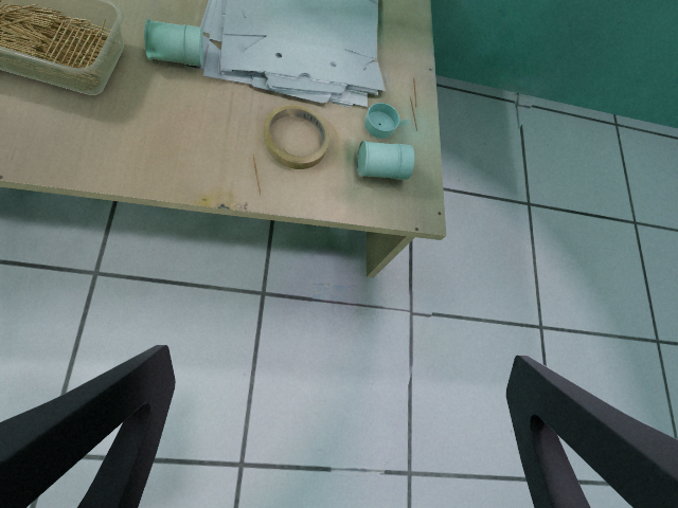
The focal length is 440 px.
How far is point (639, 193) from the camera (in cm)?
111.4
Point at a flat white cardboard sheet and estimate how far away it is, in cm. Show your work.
Pixel: (302, 84)
Endpoints: (268, 77), (346, 86)
Span in the image = sqrt((346 - 268)^2 + (86 - 77)^2) = 79 px
Real span ≈ 11.3 cm
Distance = focal length * real span / span in the image = 440 * 11.3 / 79 = 62.9 cm
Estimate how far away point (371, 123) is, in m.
0.623
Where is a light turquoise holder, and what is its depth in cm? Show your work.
Pixel: (372, 165)
Endpoints: (357, 158), (414, 162)
Span in the image = sqrt((414 - 357)^2 + (162 - 158)^2) = 57 px
Real span ≈ 8.1 cm
Distance = focal length * real span / span in the image = 440 * 8.1 / 57 = 62.5 cm
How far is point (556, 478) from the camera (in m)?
0.096
